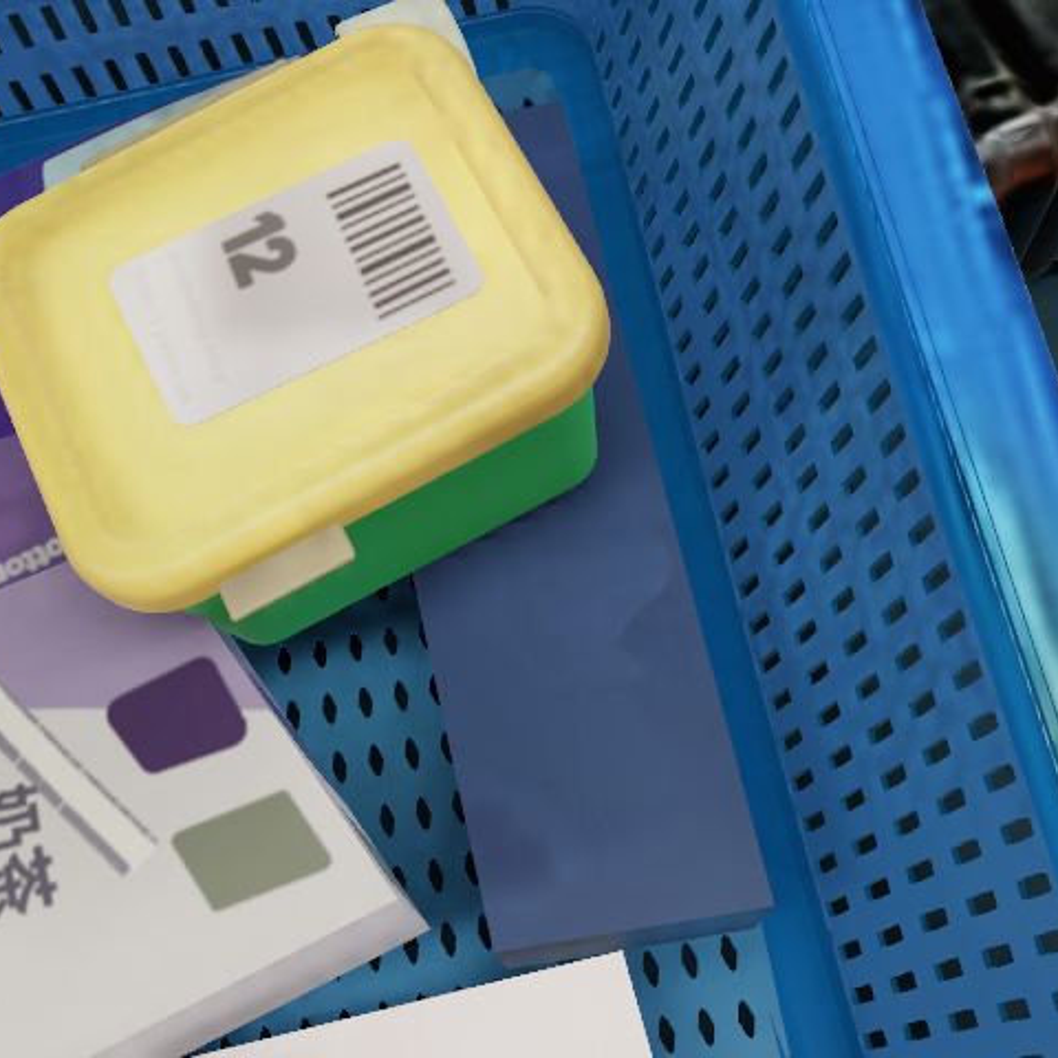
Operator: need width of the yellow lidded tub seen at (166,391)
Tell me briefly.
Robot: 8.5 centimetres, roughly.
